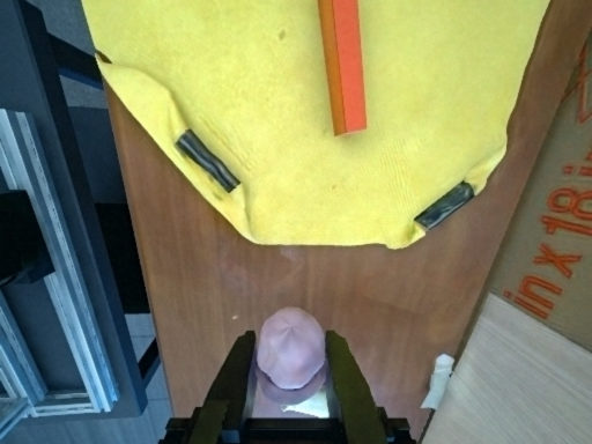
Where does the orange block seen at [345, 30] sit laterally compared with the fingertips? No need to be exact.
Right: 3 cm
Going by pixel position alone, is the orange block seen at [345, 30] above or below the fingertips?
Above
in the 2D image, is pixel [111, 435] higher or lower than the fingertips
Lower
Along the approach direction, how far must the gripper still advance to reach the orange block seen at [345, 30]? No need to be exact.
Around 4 cm
